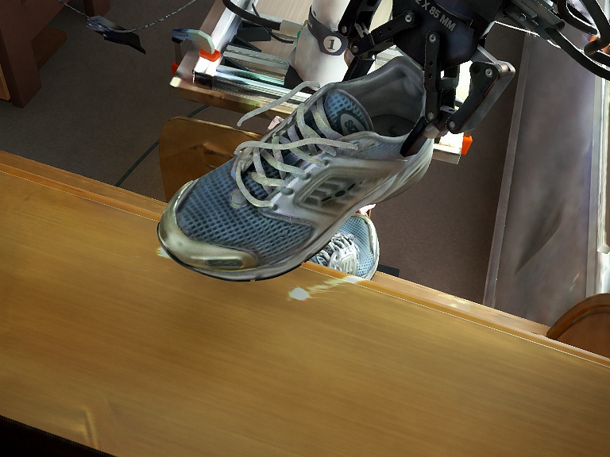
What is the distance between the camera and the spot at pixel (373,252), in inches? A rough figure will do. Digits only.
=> 44
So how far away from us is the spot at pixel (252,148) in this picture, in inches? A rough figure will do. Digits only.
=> 21
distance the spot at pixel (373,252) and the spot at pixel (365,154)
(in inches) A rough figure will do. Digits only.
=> 24
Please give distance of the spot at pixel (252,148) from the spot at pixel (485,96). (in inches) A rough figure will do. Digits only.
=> 7
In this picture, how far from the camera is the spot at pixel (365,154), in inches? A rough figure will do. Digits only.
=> 20
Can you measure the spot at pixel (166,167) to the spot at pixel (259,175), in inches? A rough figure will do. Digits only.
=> 34
